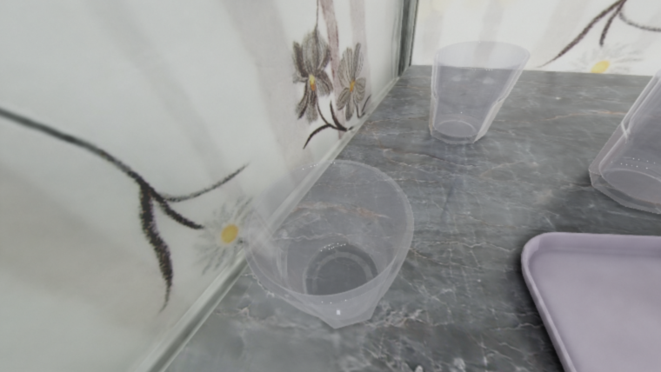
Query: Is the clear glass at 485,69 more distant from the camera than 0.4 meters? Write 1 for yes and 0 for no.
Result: 0
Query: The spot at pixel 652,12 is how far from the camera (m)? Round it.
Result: around 0.31 meters
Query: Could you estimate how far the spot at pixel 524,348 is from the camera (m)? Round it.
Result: around 0.14 meters
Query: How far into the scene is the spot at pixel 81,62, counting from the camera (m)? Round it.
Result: around 0.11 meters
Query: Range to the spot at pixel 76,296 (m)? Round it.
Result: around 0.14 meters
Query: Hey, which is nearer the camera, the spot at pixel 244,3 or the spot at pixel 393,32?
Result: the spot at pixel 244,3
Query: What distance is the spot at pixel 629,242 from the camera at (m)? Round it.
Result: around 0.16 meters
